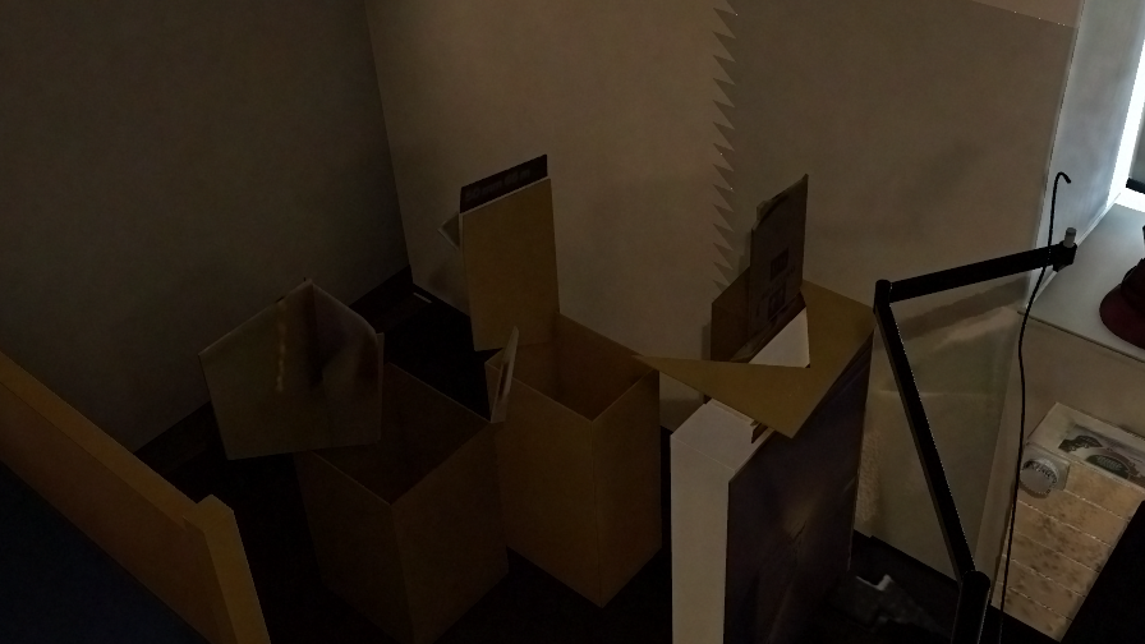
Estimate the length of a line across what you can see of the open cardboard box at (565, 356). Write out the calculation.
True size ≈ 90.9 cm
Edge pixels: (537, 182), (606, 604)
Size in the image = √((606 - 537)² + (604 - 182)²) = 428 px
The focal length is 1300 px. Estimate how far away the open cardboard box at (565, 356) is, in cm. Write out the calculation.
Depth = focal length × true size / size in the image = 1300 × 90.9 / 428 = 276.1 cm
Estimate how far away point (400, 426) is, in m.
2.86
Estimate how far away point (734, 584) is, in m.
2.27
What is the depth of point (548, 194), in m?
2.57
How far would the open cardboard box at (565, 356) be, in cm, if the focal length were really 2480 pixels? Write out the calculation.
Depth = focal length × true size / size in the image = 2480 × 90.9 / 428 = 526.7 cm
